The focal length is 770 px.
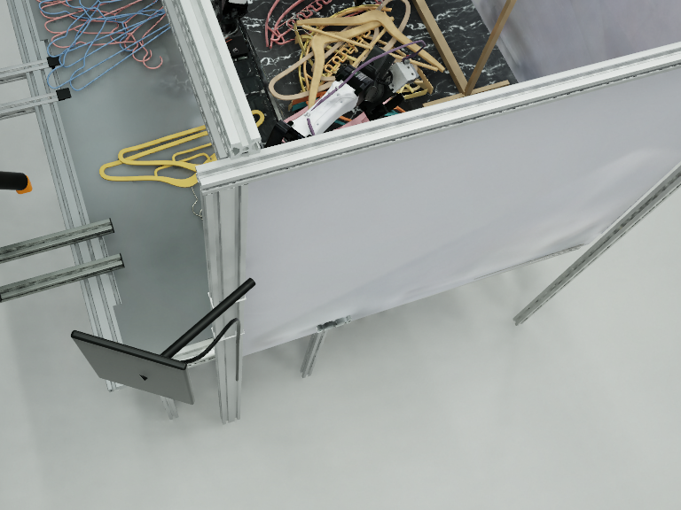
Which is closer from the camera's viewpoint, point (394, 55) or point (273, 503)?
point (394, 55)

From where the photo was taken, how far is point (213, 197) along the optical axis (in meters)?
1.040

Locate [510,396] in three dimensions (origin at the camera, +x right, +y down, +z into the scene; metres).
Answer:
(0.595, 0.495, 2.712)

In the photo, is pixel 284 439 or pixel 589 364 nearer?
pixel 284 439

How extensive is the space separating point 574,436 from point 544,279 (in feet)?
1.907

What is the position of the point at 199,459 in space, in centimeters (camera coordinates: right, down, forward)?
(-45.8, 66.4, 249.8)

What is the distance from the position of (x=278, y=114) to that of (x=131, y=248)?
55.9cm

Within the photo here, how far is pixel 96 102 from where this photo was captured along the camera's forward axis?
6.849 ft

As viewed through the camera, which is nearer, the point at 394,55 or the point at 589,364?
the point at 394,55

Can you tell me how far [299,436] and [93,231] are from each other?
104.3cm

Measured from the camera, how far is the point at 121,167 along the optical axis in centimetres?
202.3

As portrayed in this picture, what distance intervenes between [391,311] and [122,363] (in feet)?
5.571

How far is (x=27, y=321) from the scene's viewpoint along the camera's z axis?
8.521 ft

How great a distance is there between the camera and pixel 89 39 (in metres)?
2.161

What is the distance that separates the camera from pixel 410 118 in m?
1.056

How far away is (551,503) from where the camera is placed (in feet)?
8.490

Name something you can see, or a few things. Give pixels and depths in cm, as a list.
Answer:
- wooden hanger [385, 19]: 222.2 cm
- mustard hanger [171, 136]: 206.7 cm
- wooden clothes rack [442, 50]: 226.7 cm

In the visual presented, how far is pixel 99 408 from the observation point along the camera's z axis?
2.519m
